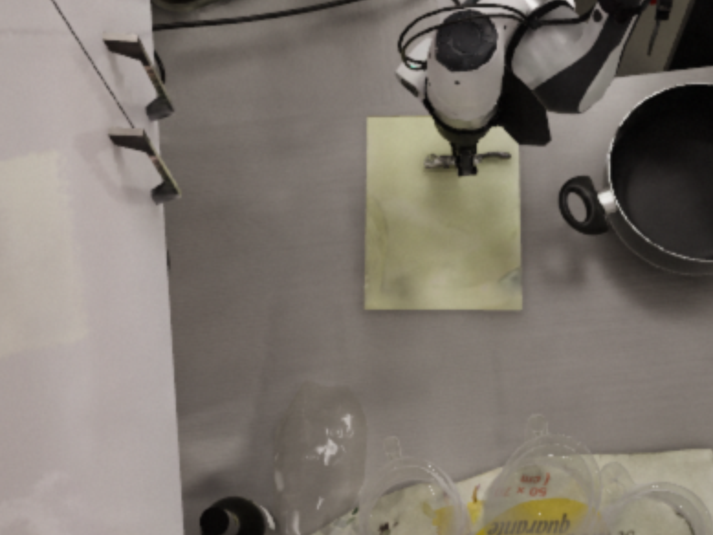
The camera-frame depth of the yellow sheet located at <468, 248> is 160 cm.
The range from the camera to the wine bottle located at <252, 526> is 133 cm.
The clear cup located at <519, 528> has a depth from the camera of 134 cm.
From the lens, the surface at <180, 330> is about 160 cm away.
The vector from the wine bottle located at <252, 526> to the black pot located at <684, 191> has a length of 74 cm.
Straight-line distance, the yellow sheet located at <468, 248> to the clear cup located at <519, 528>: 42 cm.
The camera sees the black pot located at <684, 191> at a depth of 160 cm.
